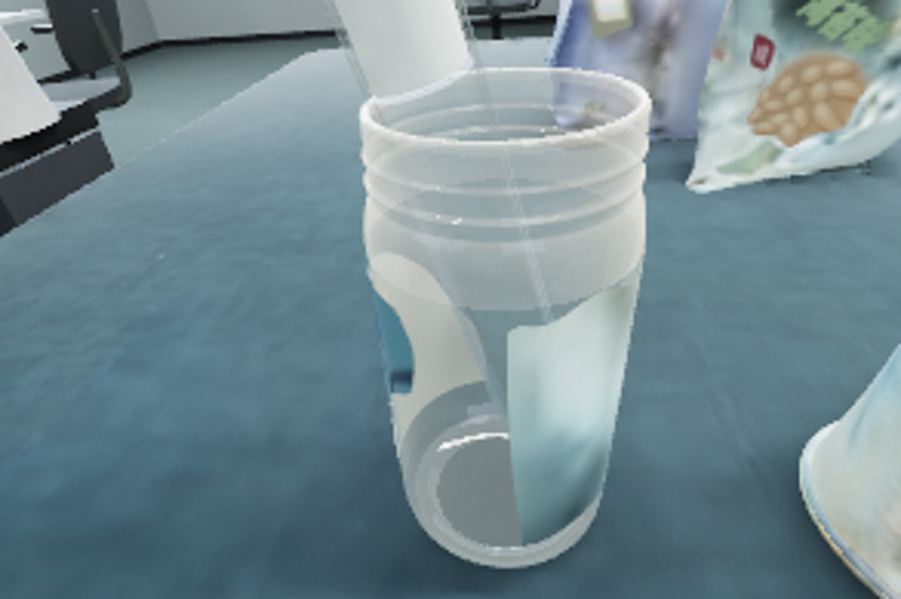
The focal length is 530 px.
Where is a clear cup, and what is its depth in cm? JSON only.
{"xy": [518, 419], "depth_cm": 10.1}
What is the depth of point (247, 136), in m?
0.49
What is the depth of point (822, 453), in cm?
15.1
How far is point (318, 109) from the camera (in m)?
0.55
